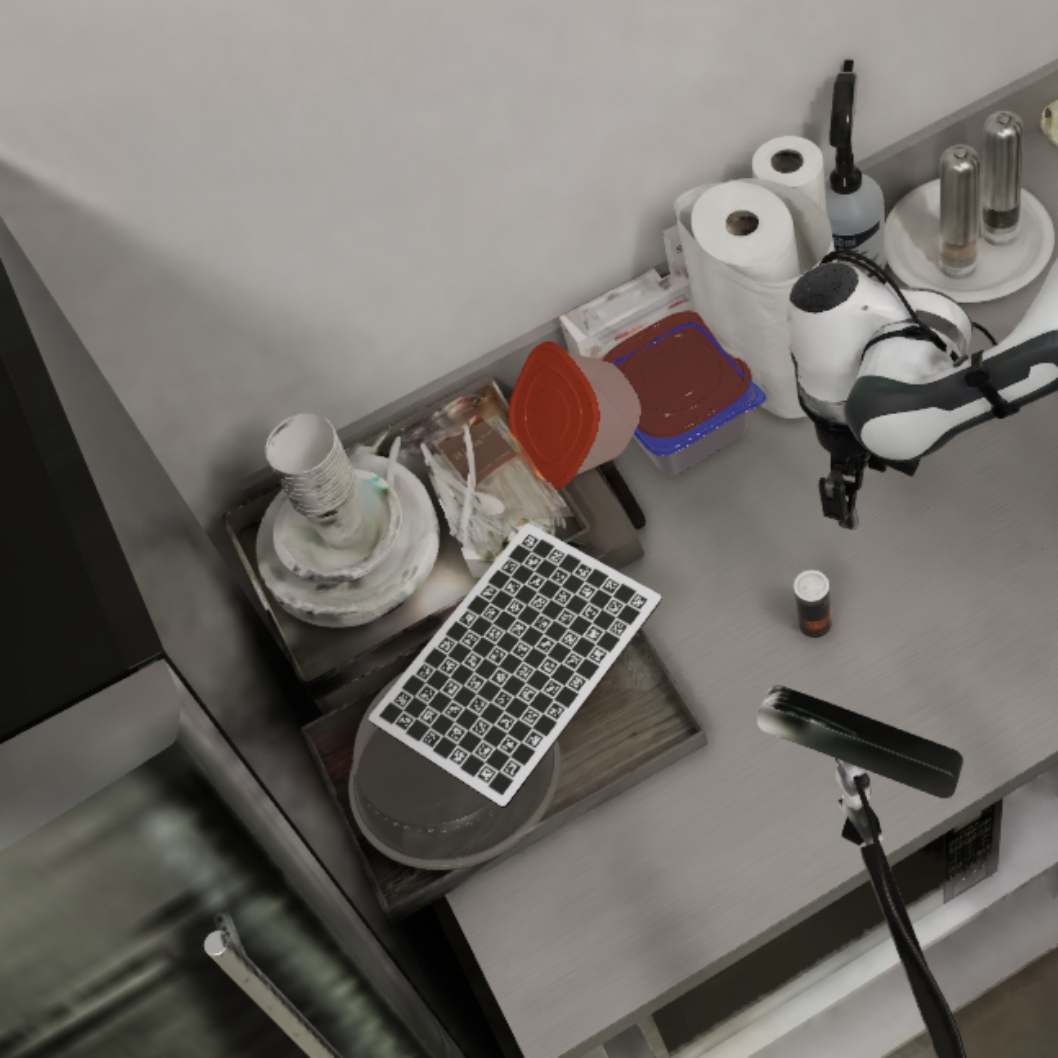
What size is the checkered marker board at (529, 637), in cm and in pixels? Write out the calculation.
Actual size ~ 30.0 cm
Edge pixels: (435, 765), (590, 557)
Apparent size = sqrt((590 - 435)**2 + (765 - 557)**2) = 259 px
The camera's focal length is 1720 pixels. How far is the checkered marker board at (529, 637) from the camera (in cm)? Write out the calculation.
Depth = focal length * actual size / apparent size = 1720 * 30.0 / 259 = 199.2 cm
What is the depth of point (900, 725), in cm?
194.7
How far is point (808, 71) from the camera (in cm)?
216.4
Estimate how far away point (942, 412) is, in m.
1.602
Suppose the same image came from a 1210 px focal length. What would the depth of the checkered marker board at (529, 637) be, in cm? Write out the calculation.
Depth = focal length * actual size / apparent size = 1210 * 30.0 / 259 = 140.2 cm
